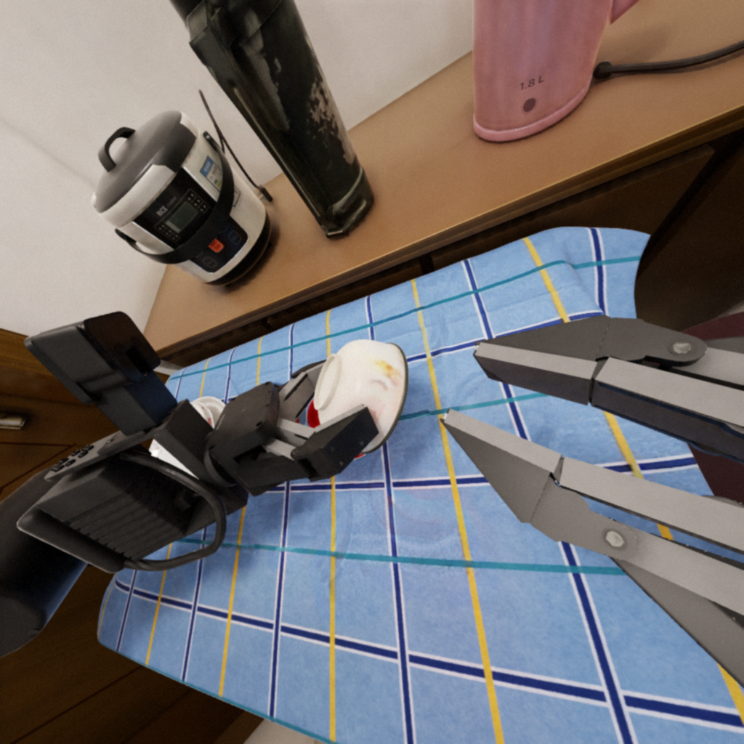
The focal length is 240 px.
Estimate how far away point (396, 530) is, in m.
0.276
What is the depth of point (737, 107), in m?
0.236
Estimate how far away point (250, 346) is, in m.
0.493
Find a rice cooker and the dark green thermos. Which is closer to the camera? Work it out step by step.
Rice cooker: pixel (194, 188), depth: about 36.0 cm
Dark green thermos: pixel (282, 77), depth: about 25.6 cm
Depths: 25.6 < 36.0
Closer to the camera: dark green thermos
